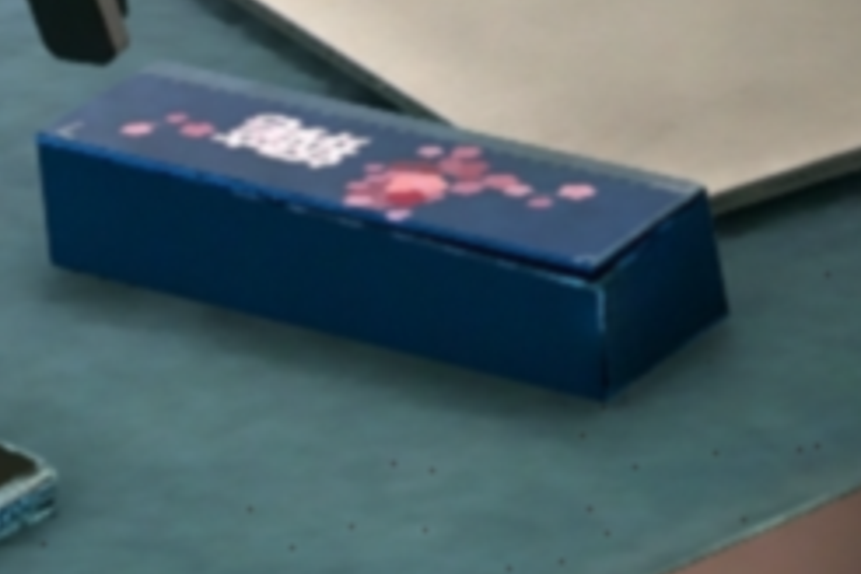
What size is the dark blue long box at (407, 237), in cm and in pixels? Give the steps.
Real size ≈ 17.1 cm
Edges: (38, 153), (727, 310)
Apparent size = √((727 - 38)² + (310 - 153)²) = 707 px
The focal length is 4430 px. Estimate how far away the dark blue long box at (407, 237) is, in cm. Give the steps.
Distance from the camera = focal length × real size / apparent size = 4430 × 17.1 / 707 = 107.1 cm
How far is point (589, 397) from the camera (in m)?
0.982
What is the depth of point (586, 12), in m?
1.164
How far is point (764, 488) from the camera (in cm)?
93.8
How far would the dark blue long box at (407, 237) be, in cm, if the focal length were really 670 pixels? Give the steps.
Distance from the camera = focal length × real size / apparent size = 670 × 17.1 / 707 = 16.2 cm
